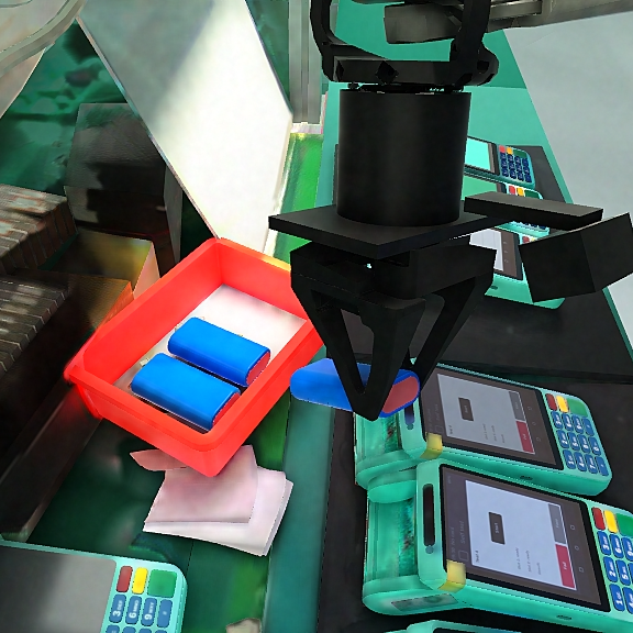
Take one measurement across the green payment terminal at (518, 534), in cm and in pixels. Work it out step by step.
True size: about 7.7 cm
Edge pixels: (512, 615), (523, 481)
Size in the image = sqrt((523 - 512)^2 + (615 - 481)^2) = 134 px
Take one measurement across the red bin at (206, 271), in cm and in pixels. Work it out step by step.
True size: about 16.8 cm
Edge pixels: (133, 433), (275, 258)
Size in the image = sqrt((275 - 133)^2 + (433 - 258)^2) = 225 px
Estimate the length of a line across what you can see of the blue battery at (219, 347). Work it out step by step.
True size: about 3.4 cm
Edge pixels: (209, 371), (227, 330)
Size in the image = sqrt((227 - 209)^2 + (371 - 330)^2) = 45 px
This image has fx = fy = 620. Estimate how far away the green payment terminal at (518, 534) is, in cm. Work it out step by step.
Depth = focal length * true size / size in the image = 620 * 7.7 / 134 = 35.6 cm
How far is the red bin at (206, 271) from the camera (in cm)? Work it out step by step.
Depth = focal length * true size / size in the image = 620 * 16.8 / 225 = 46.3 cm
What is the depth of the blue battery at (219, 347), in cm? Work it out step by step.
Depth = focal length * true size / size in the image = 620 * 3.4 / 45 = 46.8 cm
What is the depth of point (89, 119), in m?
0.59
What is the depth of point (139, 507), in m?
0.41
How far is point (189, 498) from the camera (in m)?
0.41
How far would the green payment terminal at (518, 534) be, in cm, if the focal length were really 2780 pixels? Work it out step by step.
Depth = focal length * true size / size in the image = 2780 * 7.7 / 134 = 159.7 cm
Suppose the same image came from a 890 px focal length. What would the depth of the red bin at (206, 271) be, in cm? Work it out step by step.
Depth = focal length * true size / size in the image = 890 * 16.8 / 225 = 66.5 cm
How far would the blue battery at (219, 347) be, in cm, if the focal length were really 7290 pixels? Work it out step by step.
Depth = focal length * true size / size in the image = 7290 * 3.4 / 45 = 550.8 cm
